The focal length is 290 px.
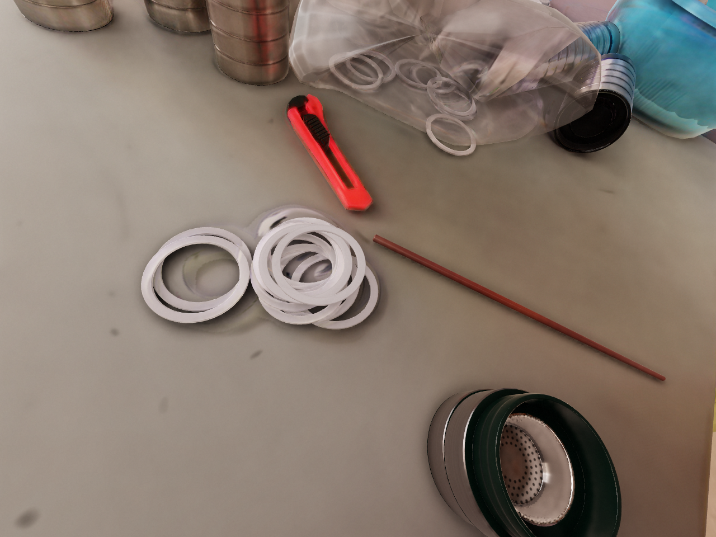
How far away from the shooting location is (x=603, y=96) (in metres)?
0.316

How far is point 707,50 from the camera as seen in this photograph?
34.7 cm

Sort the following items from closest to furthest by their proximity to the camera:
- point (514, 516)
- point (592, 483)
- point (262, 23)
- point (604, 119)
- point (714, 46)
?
point (514, 516) → point (592, 483) → point (262, 23) → point (604, 119) → point (714, 46)

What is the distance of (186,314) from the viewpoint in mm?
166

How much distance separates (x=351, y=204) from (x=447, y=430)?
16.2cm

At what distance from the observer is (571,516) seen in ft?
0.428

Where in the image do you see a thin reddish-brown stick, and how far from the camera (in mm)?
(596,344), 224 mm

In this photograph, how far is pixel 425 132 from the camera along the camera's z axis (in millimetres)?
306

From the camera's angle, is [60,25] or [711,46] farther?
[711,46]

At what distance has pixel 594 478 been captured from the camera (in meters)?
0.135

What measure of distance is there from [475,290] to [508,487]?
0.122 metres

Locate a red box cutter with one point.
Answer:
[310, 117]

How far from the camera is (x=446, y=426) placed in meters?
0.157

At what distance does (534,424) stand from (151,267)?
0.230 meters

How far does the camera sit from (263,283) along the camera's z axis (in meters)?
0.176

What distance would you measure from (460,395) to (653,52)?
52.5 cm

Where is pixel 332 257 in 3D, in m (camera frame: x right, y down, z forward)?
(-0.018, -0.008, 0.202)

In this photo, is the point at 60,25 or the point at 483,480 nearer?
the point at 483,480

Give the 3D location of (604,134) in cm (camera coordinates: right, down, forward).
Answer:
(28.5, -15.5, 33.8)
